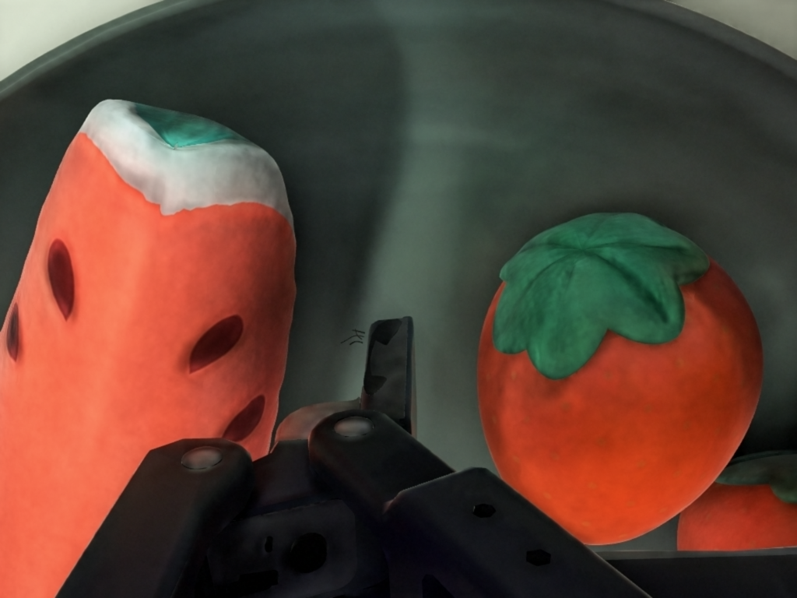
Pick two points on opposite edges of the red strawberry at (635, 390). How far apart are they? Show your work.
Real span ≈ 4.8 cm
Edges: (501, 284), (727, 463)
Span in pixels = sqrt((727 - 501)^2 + (463 - 284)^2) = 288 px
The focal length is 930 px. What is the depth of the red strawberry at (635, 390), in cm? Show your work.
Distance = focal length * real span / span in pixels = 930 * 4.8 / 288 = 15.5 cm
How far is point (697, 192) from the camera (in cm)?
17.7
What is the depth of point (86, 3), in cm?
17.8
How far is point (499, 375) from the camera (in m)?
0.157
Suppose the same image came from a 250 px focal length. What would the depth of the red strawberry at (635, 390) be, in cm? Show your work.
Distance = focal length * real span / span in pixels = 250 * 4.8 / 288 = 4.2 cm
